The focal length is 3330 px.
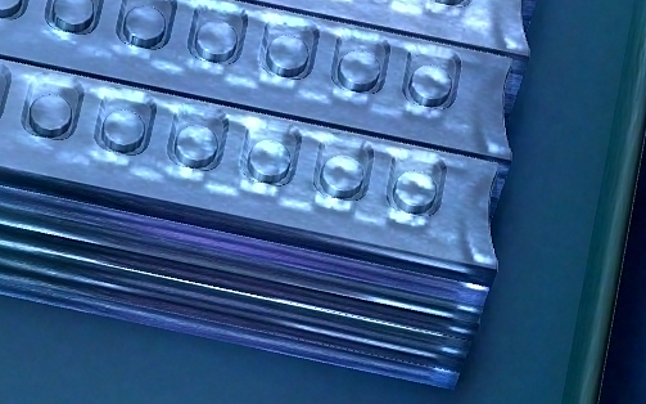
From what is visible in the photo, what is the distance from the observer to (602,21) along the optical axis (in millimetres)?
1014

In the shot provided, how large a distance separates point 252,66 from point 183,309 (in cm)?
7.4

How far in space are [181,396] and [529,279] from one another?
0.11 metres

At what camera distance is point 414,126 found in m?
0.90

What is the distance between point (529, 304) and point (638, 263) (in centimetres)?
94.1

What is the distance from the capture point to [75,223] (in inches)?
35.37

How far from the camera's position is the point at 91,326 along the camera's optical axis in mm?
939

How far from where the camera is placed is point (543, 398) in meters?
0.95

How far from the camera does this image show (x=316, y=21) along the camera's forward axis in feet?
3.00

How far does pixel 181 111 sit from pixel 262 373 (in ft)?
0.28

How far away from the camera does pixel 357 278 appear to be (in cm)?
89.8

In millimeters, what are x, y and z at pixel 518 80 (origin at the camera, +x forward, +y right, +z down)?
(929, 54, -34)

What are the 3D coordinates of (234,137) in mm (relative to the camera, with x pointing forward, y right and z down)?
(893, -24, -17)

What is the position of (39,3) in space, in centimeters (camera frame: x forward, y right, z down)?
(90.6, -7.8, -5.4)

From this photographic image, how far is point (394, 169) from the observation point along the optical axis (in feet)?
2.95

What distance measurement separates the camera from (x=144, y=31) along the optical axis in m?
0.91

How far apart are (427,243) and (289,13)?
0.259 ft
